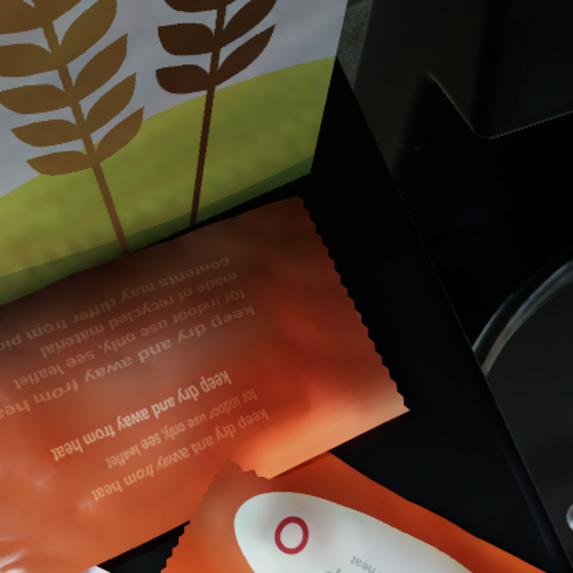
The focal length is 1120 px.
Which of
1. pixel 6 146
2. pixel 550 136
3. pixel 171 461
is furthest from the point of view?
pixel 550 136

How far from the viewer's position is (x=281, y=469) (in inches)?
7.43

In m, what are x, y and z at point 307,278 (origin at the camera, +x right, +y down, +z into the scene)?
(0.004, -0.001, 0.201)

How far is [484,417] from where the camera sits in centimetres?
19.8

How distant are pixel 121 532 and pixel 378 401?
1.94 inches

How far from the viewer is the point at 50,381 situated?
0.19 meters

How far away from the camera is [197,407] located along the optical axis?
0.19 metres

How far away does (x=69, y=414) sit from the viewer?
0.19m

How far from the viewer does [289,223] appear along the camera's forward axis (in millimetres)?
204

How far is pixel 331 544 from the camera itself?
0.18 metres

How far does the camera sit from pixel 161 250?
0.661 ft

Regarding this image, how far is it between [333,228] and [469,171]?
0.686 feet

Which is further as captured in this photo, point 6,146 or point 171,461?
point 171,461

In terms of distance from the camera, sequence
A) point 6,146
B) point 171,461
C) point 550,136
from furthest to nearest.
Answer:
point 550,136 > point 171,461 > point 6,146

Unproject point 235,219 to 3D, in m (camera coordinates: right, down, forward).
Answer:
(-0.009, -0.012, 0.204)

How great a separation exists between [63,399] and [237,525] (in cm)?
3.7

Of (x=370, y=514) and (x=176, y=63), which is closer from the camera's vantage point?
(x=176, y=63)

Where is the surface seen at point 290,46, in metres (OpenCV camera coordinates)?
(0.001, -0.034, 0.163)

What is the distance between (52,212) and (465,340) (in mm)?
78

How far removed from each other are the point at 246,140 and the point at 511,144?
234 millimetres

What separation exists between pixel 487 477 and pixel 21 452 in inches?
3.15

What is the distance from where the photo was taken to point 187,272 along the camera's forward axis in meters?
0.20

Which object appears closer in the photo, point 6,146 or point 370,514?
point 6,146
